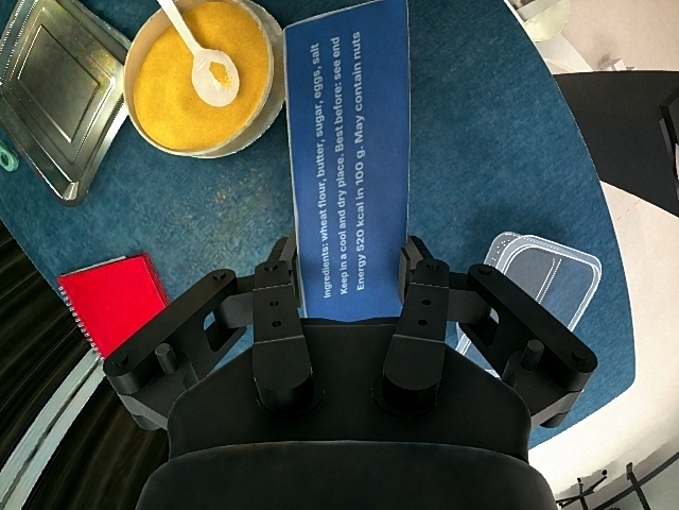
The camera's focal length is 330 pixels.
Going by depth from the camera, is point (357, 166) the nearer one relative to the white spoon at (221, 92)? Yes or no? yes
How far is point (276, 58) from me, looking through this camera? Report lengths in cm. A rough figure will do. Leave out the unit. 22
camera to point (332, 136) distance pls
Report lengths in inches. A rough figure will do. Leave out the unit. 4
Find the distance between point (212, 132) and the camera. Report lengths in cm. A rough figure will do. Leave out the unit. 21
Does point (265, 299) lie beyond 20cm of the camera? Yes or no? no
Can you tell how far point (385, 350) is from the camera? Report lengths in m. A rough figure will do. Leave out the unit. 0.08
